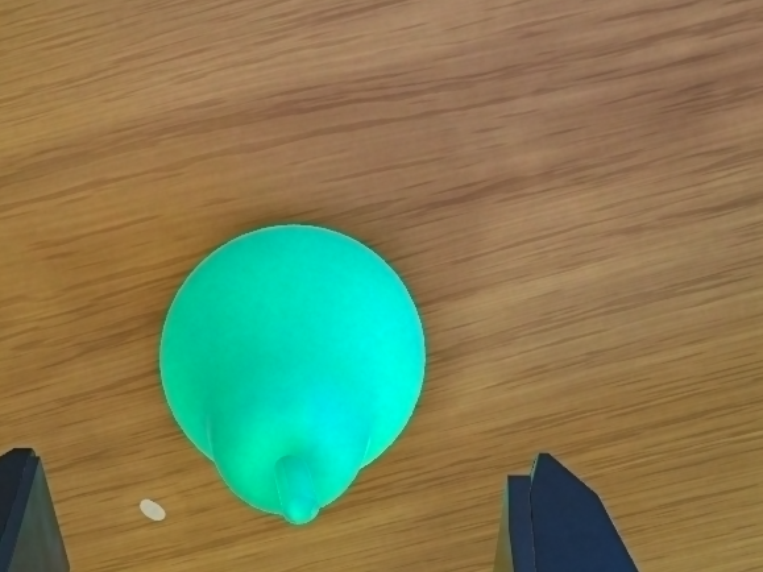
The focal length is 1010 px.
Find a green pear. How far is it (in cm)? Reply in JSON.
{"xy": [280, 389], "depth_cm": 13.0}
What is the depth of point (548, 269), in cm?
17.7
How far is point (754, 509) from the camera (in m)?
0.19
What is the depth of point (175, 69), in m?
0.17
